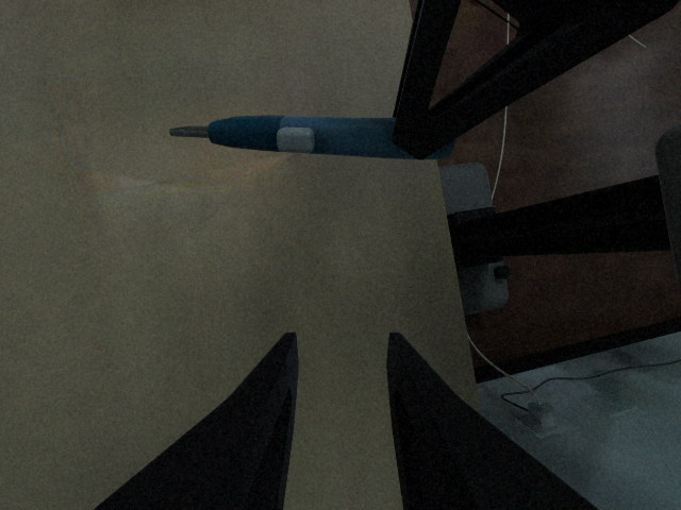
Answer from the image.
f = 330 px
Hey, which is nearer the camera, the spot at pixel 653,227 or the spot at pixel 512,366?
The spot at pixel 653,227
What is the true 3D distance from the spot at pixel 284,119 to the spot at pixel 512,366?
129.3 cm
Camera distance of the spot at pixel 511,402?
92.0 cm
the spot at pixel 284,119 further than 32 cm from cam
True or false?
False
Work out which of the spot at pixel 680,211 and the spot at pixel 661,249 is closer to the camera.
The spot at pixel 680,211
